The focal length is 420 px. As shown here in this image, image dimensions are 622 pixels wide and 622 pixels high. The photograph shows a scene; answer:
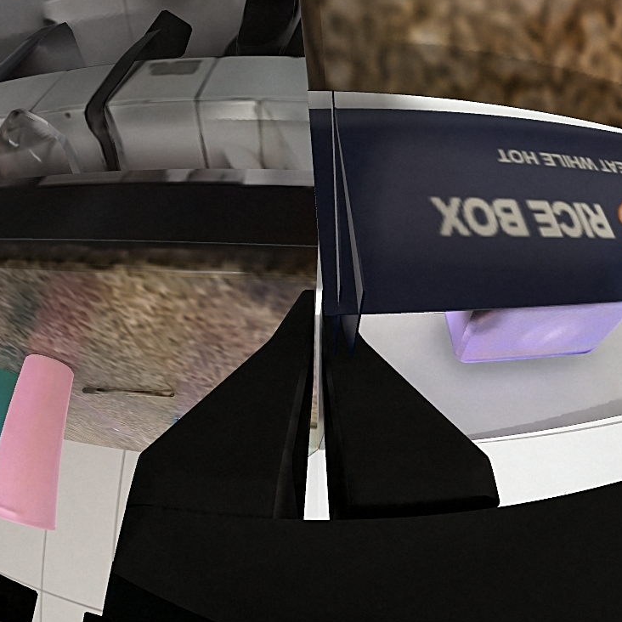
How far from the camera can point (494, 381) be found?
0.162 meters

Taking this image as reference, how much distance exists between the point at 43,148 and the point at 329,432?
42.7cm

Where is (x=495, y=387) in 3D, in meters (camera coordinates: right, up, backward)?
(0.077, -0.033, -0.161)

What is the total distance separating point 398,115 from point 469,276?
44mm

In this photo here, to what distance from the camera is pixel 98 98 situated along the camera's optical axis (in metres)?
0.345

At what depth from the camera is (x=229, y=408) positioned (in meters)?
0.061

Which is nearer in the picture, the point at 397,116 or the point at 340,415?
the point at 340,415

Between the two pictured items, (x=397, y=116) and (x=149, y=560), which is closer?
(x=149, y=560)

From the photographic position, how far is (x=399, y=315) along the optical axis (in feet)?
0.585

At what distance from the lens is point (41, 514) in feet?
1.024

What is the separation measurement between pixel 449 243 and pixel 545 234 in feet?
0.067

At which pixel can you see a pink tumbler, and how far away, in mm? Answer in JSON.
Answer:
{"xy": [47, 388], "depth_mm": 366}

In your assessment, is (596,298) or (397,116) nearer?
(596,298)

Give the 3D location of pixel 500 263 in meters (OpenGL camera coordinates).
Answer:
(0.033, 0.008, -0.066)

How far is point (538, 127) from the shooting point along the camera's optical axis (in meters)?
0.084

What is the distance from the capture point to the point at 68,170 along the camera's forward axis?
38.9 centimetres

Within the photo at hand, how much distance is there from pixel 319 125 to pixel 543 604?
9.3 cm

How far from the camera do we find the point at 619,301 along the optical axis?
0.203ft
